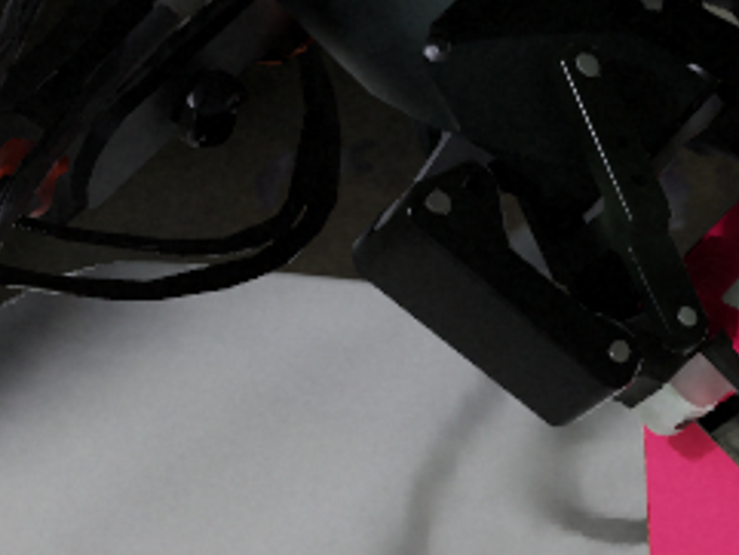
* **the spot at pixel 605,22 depth from viewpoint (mm):** 473
* **viewer distance to the spot at pixel 495,72 (mm):** 457
* **the spot at pixel 651,240 depth from viewpoint (mm):** 454
